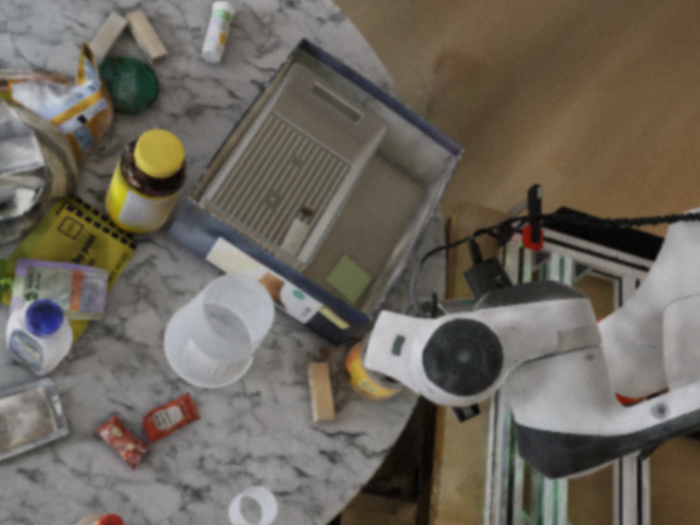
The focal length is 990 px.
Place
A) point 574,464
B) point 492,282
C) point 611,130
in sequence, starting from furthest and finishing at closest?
point 611,130
point 492,282
point 574,464

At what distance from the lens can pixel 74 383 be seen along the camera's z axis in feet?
3.837

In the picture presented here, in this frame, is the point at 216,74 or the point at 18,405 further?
the point at 216,74

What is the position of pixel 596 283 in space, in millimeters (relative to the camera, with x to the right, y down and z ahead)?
(385, 33, 1556)

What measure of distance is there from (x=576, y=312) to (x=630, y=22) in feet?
7.198

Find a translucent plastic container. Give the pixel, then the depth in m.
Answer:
(238, 319), 1.128 m

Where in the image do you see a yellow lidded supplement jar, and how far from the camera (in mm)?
(131, 189), 1161 mm

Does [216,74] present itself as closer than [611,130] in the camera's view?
Yes

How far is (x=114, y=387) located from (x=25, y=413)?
4.43 inches

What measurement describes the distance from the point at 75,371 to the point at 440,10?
174.9cm

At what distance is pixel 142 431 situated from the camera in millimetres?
1179

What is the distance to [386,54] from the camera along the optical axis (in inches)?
98.60

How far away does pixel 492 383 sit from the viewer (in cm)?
86.6

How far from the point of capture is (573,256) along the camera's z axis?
4.952ft

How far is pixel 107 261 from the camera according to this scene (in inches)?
48.73

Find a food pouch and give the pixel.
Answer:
[69,291]

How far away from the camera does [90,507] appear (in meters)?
1.125

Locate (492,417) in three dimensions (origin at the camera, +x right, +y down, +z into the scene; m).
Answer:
(0.199, 0.216, 1.386)

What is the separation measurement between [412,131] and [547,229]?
278mm

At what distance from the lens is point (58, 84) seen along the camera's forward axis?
123.2 cm
